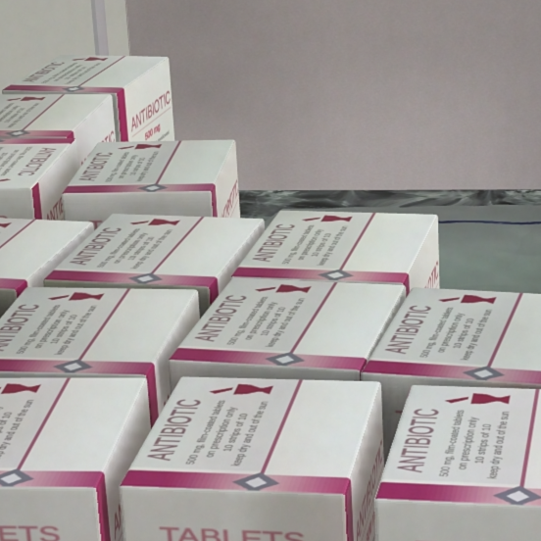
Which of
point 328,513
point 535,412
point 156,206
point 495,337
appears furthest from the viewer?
point 156,206

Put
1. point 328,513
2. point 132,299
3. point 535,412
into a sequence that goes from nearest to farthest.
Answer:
point 328,513 → point 535,412 → point 132,299

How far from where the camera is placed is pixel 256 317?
1.847 ft

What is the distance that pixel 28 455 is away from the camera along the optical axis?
1.572 feet

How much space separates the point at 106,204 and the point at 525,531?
293 millimetres

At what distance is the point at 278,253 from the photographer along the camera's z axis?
617mm

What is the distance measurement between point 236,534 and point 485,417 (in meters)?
0.076

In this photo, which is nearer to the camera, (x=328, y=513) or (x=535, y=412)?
(x=328, y=513)

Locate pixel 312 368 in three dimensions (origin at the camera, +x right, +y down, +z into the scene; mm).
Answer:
(12, 28, 524)

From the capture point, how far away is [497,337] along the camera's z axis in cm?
53.7

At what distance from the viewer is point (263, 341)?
544 millimetres

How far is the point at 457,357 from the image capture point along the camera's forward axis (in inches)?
20.68

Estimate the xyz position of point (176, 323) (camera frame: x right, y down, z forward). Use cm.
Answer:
(-2.9, 1.6, 56.2)

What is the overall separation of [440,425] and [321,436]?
0.031 metres

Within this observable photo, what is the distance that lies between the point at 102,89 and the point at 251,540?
0.415m

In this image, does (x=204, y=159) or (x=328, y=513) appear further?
(x=204, y=159)

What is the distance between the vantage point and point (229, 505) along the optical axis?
45.6 centimetres

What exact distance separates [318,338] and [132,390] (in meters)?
0.061

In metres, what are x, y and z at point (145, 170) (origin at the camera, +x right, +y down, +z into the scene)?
(-0.049, -0.039, 0.716)

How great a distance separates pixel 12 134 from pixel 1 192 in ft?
0.249

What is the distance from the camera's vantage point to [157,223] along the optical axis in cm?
65.3

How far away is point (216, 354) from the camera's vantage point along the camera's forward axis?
1.761ft

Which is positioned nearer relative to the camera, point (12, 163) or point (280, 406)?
point (280, 406)
